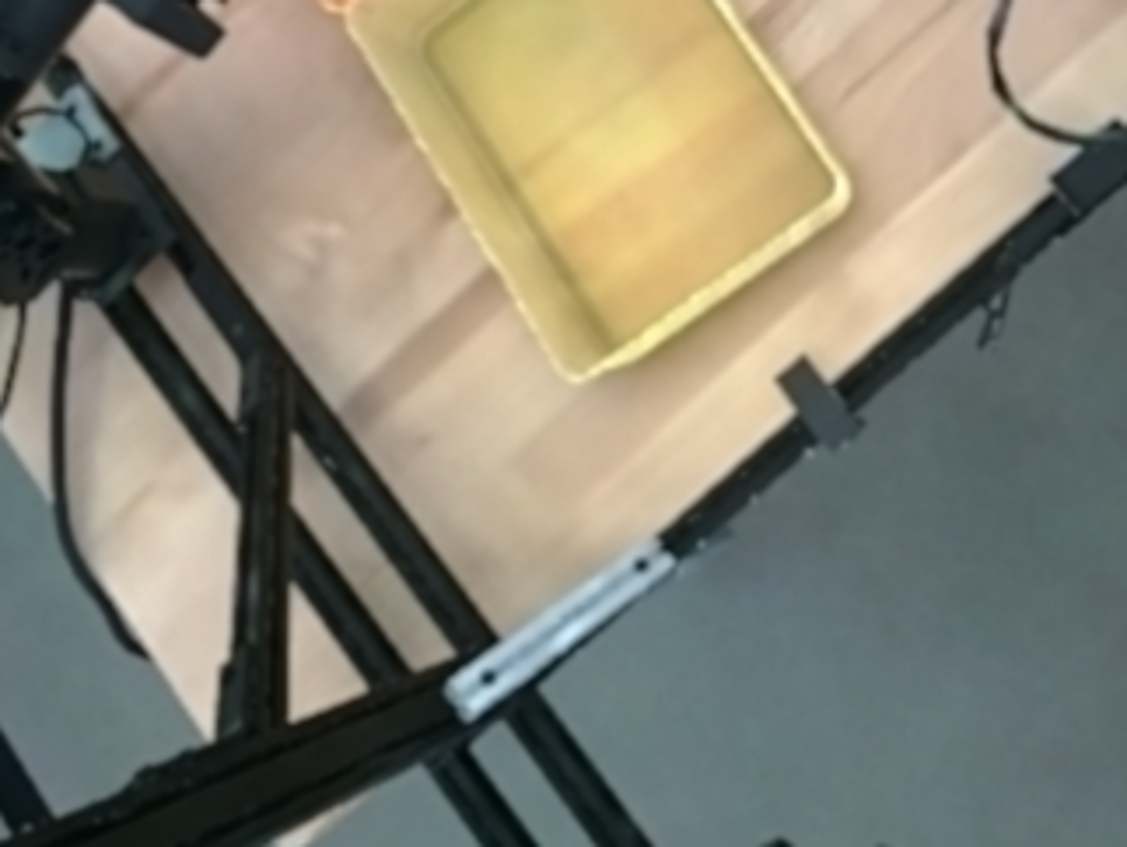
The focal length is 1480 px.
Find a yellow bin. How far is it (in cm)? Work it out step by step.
Location: (638, 124)
Endpoints: (451, 196), (731, 5)
Size in the image = sqrt((731 - 451)**2 + (196 - 5)**2) = 339 px
True size ~ 18.8 cm
Depth = focal length * true size / size in the image = 1480 * 18.8 / 339 = 82.1 cm
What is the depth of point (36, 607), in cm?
192.1
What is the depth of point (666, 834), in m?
1.677
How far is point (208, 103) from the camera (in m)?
0.916
